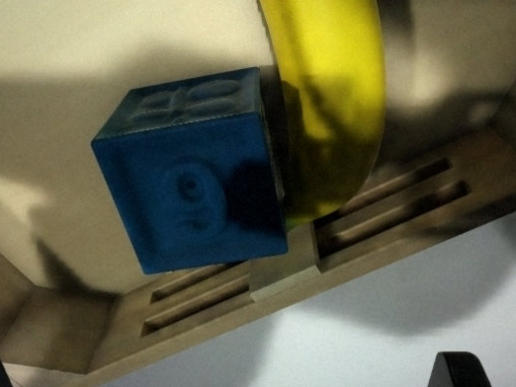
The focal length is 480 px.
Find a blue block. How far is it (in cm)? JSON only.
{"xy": [180, 172], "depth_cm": 15.3}
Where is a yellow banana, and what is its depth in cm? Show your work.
Pixel: (331, 141)
Edge pixels: (286, 115), (385, 103)
Apparent size = √((385 − 286)² + (115 − 103)²) = 100 px
Physical size ≈ 3.5 cm
Depth = focal length × physical size ÷ apparent size = 480 × 3.5 ÷ 100 = 16.8 cm
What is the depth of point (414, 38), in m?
0.184
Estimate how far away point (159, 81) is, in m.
0.191
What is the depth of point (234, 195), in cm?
16.1
